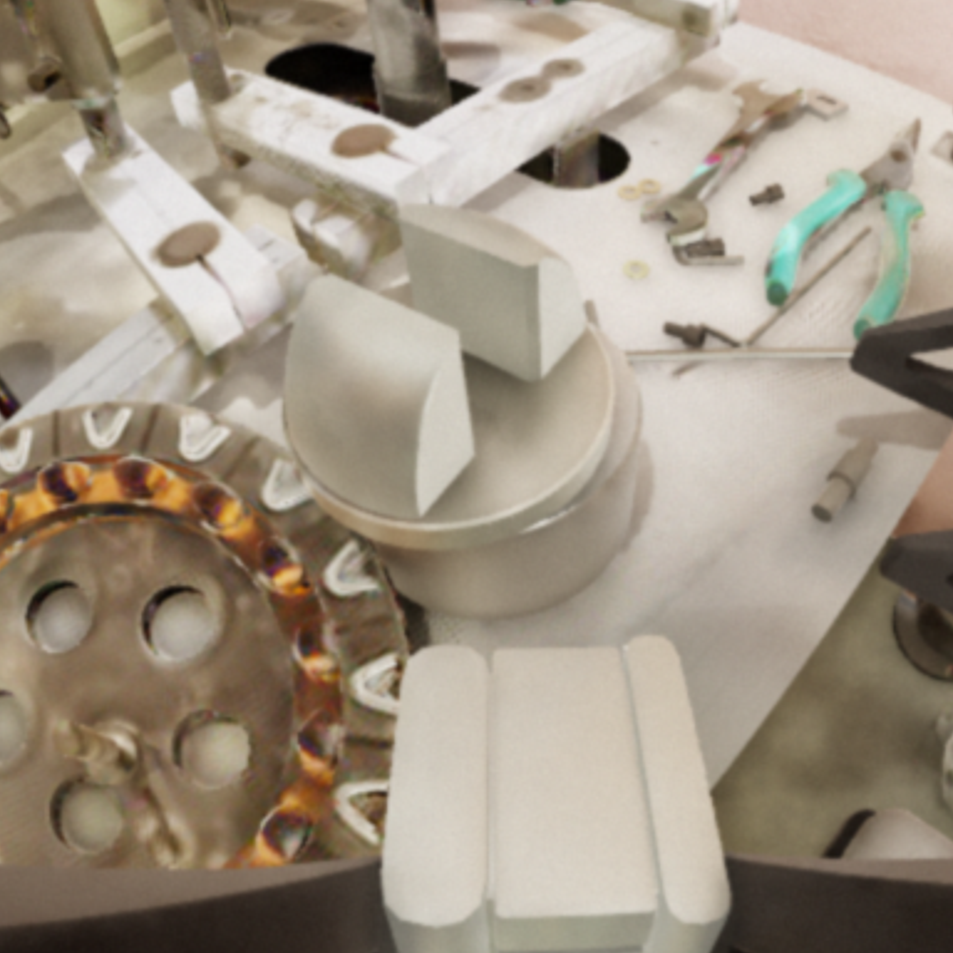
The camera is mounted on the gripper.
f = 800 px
How far does the hand have to reach forward to get level with the silver slotted cylindrical fixture near x=455, y=415? [cm] Number only.
7.0
The spindle post near x=398, y=18: nearer than 20 cm to the end effector's fingertips? Answer yes or no.
no
Looking at this wrist-camera photo, should the end effector go up or down to be pointed right at the silver slotted cylindrical fixture near x=455, y=415?
up
my fingertips and the metal fixture near x=368, y=155, less than 10 cm apart? Answer yes or no.
no
